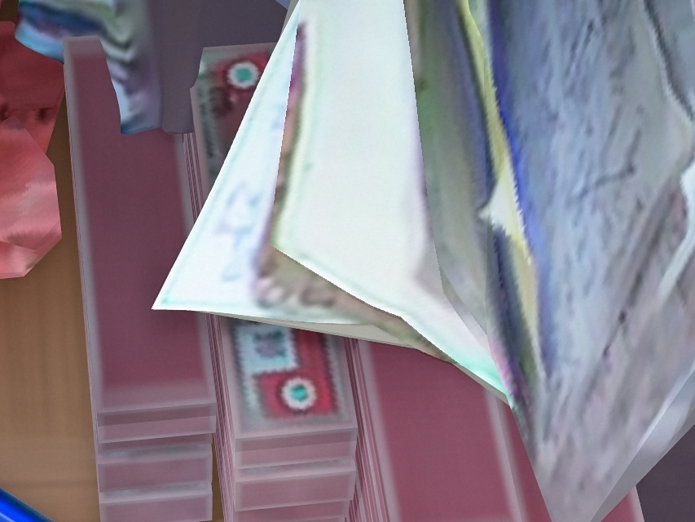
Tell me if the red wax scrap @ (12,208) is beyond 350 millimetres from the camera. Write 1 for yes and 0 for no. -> 1
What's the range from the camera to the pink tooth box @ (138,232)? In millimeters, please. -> 451
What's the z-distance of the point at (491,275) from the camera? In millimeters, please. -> 414
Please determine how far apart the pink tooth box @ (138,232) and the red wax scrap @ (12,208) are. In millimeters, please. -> 50
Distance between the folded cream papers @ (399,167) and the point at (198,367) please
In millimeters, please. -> 53
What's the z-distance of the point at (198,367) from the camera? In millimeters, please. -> 433
